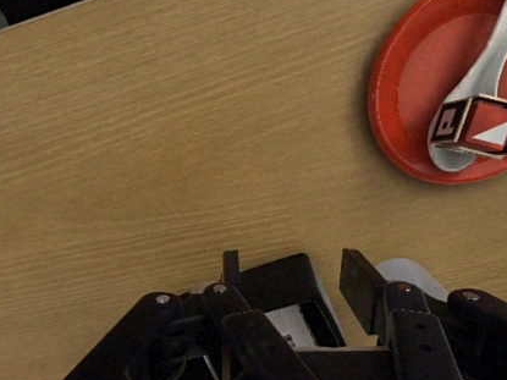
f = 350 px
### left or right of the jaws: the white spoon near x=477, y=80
right

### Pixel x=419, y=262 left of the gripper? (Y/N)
N

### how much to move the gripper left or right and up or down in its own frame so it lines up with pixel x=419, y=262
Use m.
right 0.133, down 0.051

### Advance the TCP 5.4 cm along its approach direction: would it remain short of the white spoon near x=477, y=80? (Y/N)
Y

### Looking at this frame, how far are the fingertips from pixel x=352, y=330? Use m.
0.193

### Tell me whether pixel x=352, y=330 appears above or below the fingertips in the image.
below

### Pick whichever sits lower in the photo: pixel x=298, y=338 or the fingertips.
pixel x=298, y=338

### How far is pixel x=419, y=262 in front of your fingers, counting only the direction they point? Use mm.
120

